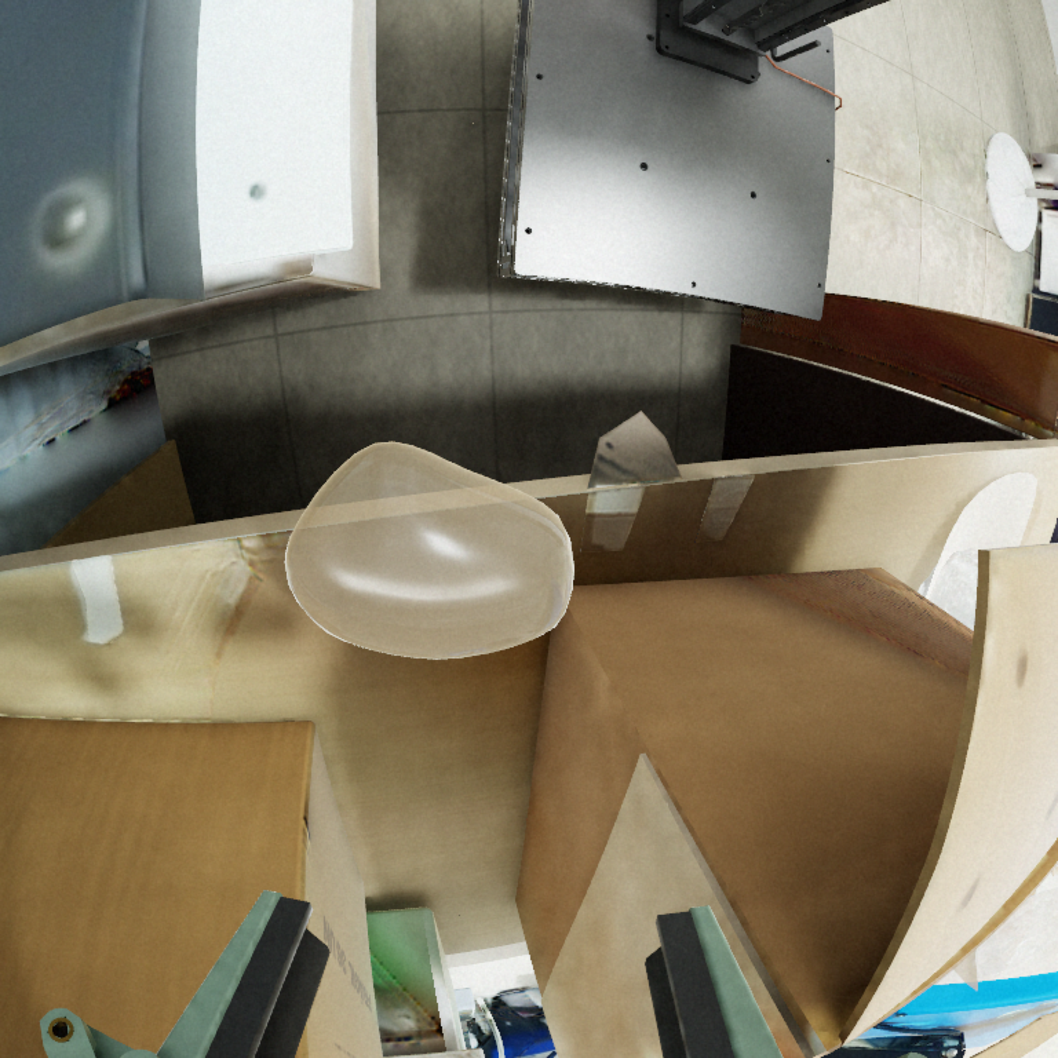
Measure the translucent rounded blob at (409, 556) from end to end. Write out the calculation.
Physical span ≈ 12.4 cm
Edge pixels: (304, 511), (559, 620)
Span in the image = √((559 - 304)² + (620 - 511)²) = 277 px
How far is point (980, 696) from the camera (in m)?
0.075
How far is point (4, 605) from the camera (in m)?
0.214
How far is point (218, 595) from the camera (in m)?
0.250
